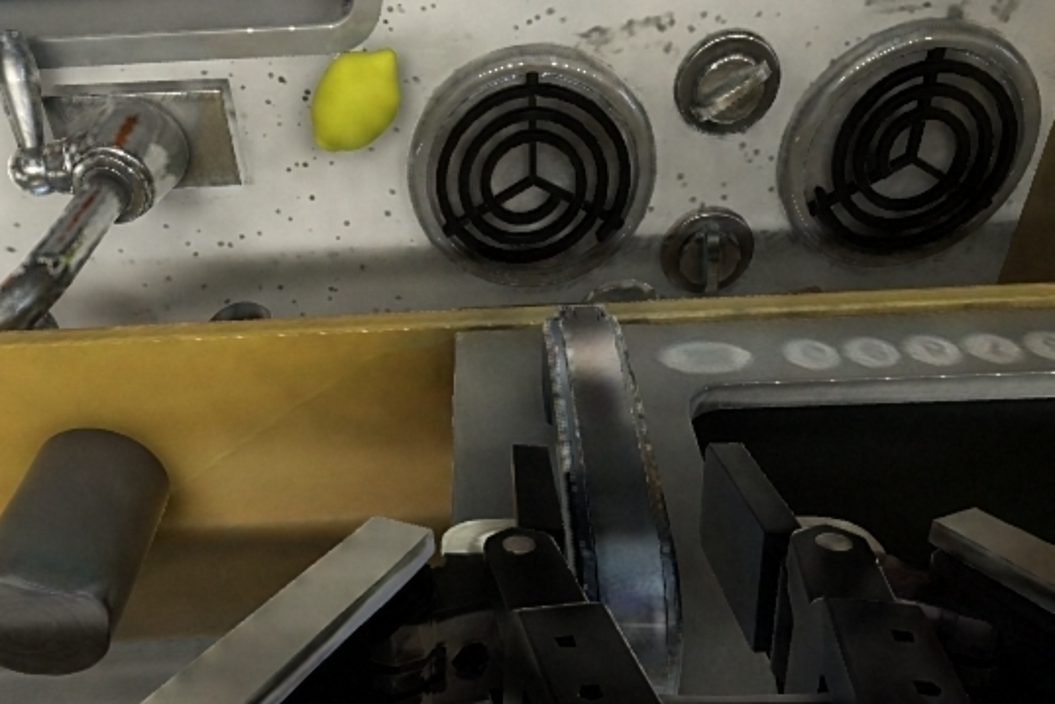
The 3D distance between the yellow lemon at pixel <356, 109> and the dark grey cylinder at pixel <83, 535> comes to 25.9cm.
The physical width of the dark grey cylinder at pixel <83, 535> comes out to 4.2cm.
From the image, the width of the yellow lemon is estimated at 4.3cm.
